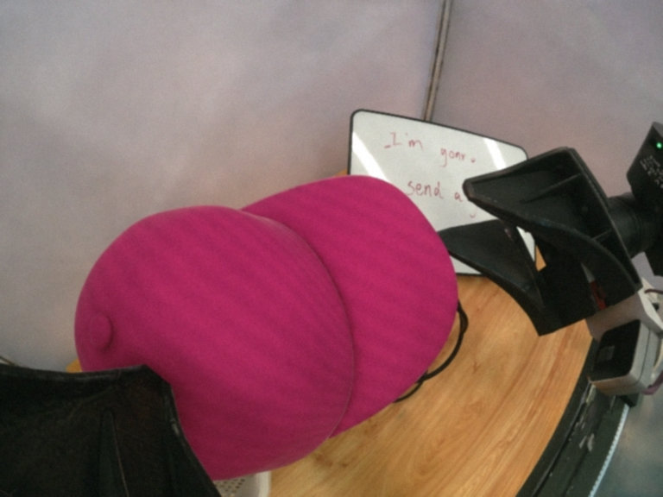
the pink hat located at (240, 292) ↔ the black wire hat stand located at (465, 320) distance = 22.8cm
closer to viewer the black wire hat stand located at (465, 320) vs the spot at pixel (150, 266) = The spot at pixel (150, 266)
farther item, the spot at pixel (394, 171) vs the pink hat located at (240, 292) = The spot at pixel (394, 171)
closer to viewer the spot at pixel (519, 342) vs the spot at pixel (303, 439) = The spot at pixel (303, 439)
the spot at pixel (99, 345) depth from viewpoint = 8.8cm
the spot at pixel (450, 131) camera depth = 54.5cm
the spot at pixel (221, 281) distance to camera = 11.1cm
